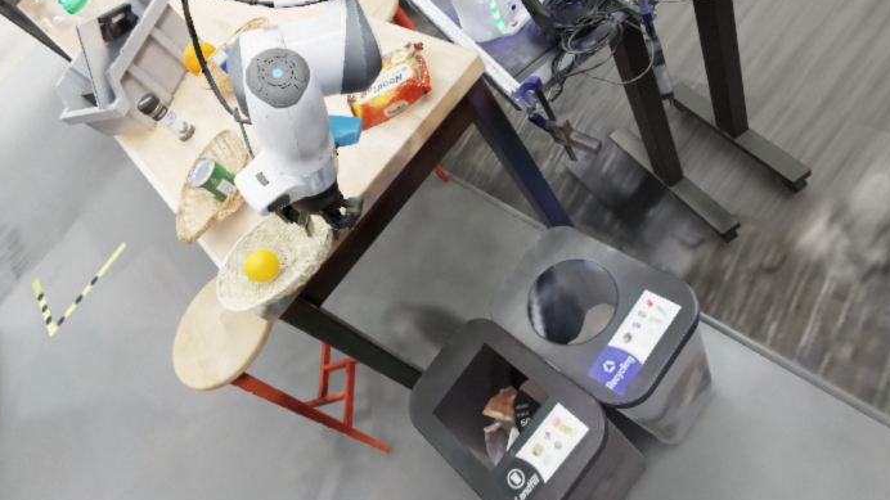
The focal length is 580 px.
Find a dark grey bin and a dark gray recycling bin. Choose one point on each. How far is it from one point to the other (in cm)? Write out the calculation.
Dark grey bin: at (553, 468), depth: about 107.1 cm
Dark gray recycling bin: at (637, 314), depth: about 113.6 cm
Offset across the image: about 32.7 cm
Depth offset = 113.6 - 107.1 = 6.5 cm
Distance = sqrt(offset across the image^2 + depth offset^2) = sqrt(32.7^2 + 6.5^2) = 33.3 cm
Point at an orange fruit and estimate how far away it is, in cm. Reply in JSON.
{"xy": [270, 266], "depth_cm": 95.2}
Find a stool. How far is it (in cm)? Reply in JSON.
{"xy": [223, 342], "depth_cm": 144.1}
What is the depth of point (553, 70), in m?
1.05
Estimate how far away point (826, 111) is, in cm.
172.1
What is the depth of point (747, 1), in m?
2.05
